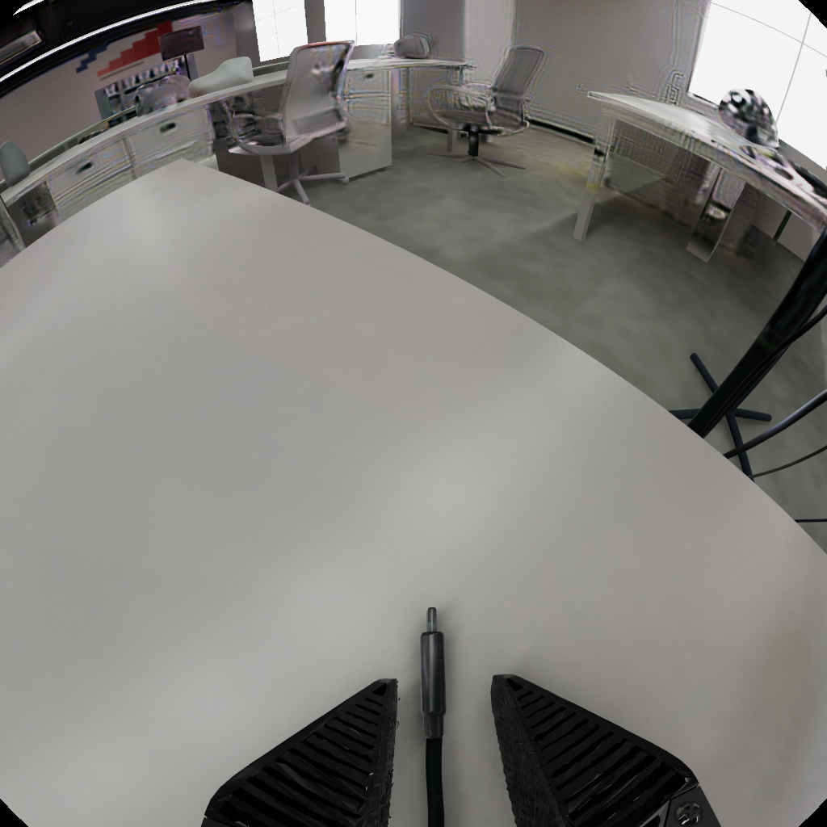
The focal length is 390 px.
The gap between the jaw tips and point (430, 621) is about 22 millimeters.
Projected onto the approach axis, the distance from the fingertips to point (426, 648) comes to 15 millimeters.
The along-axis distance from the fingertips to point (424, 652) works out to 14 millimeters.
